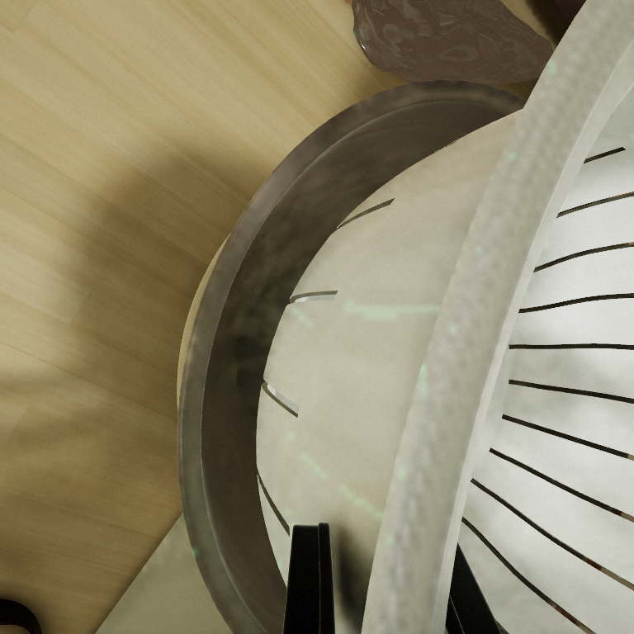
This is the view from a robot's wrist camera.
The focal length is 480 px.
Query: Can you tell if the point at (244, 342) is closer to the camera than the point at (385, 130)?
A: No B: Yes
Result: A
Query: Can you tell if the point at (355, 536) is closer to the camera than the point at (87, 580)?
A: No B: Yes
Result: B
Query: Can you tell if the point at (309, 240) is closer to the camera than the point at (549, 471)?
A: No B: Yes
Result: A
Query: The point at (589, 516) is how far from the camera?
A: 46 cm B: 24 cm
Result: B
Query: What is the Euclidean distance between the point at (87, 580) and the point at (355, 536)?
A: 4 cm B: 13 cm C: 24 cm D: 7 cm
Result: C
